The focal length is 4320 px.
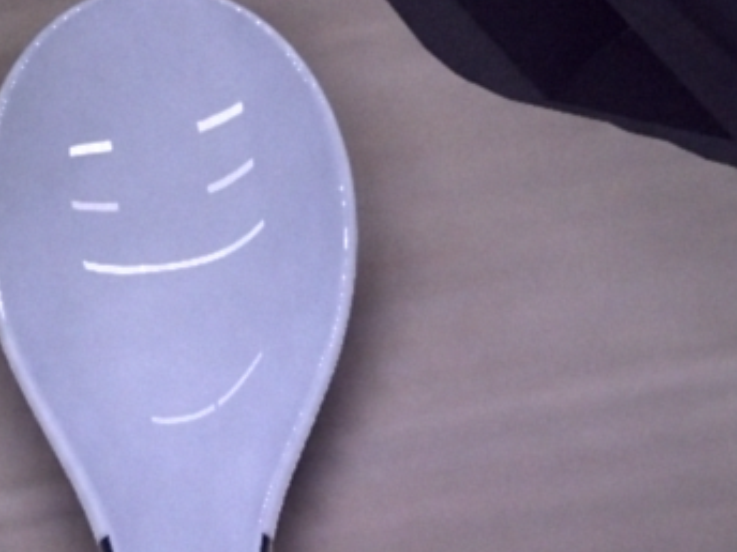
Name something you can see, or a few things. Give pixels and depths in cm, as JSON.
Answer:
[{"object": "white ceramic spoon", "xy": [193, 358], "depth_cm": 46.5}]

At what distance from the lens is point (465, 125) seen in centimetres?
49.5

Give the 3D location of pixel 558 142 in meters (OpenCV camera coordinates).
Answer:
(0.022, -0.015, 0.495)

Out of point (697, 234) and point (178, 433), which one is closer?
point (178, 433)

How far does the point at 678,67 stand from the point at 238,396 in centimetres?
22.6

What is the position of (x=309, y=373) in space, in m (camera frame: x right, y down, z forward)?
(-0.006, 0.010, 0.459)

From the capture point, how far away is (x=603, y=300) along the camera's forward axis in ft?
1.579

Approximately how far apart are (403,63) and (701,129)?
0.254 metres

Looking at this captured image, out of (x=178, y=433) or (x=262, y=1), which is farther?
(x=262, y=1)

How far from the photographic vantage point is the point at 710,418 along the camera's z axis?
0.472 metres

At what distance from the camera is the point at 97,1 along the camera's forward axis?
0.472 meters

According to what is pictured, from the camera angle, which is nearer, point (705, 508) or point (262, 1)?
point (705, 508)

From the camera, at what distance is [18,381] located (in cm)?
45.6

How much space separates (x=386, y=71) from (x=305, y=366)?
52 millimetres

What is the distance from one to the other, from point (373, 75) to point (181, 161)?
1.34 inches

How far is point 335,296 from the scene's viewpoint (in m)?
0.463

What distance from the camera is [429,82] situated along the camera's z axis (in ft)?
1.637

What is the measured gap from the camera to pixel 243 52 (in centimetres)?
47.4
